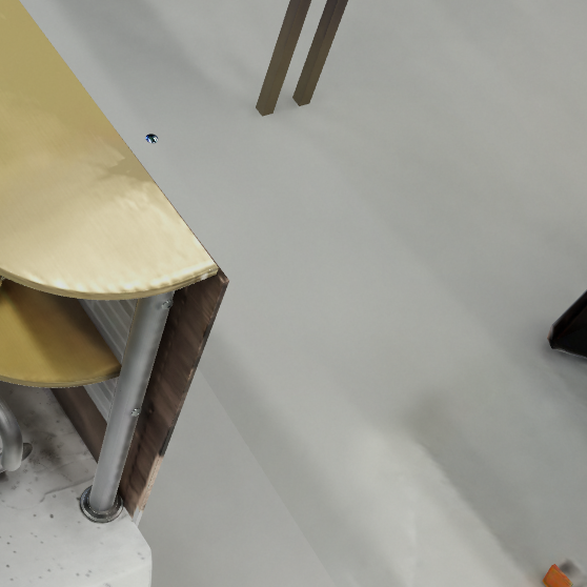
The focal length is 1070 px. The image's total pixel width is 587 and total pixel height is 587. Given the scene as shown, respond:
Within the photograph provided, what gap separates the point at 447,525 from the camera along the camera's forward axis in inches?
73.12

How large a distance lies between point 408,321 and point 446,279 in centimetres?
15.2

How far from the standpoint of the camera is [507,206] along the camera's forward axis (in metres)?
2.387

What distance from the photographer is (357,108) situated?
2454 mm

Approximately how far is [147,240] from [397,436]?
124.4 centimetres

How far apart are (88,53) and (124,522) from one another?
148.8 cm

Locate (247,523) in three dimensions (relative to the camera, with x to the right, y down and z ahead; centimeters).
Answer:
(-7.5, 37.7, 175.6)

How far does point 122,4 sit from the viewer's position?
8.081ft

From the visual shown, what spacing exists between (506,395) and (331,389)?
0.348 meters

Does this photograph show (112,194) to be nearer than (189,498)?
Yes

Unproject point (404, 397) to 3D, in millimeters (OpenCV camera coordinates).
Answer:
(203, 191, 1998)

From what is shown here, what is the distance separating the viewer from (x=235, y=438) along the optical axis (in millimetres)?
1847

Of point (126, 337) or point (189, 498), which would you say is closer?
point (126, 337)

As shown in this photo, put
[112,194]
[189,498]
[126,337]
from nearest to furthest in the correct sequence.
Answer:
[112,194]
[126,337]
[189,498]

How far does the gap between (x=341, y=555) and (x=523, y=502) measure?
0.369 m

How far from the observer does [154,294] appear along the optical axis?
0.748m

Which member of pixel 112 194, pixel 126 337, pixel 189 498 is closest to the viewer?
pixel 112 194

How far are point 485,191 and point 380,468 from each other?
2.557 ft

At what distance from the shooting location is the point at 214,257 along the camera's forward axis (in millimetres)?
2080

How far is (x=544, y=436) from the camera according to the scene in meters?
2.031

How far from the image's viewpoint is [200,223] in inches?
83.57

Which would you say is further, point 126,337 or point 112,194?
point 126,337

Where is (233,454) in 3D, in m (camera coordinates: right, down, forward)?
(-0.103, 0.276, 1.826)
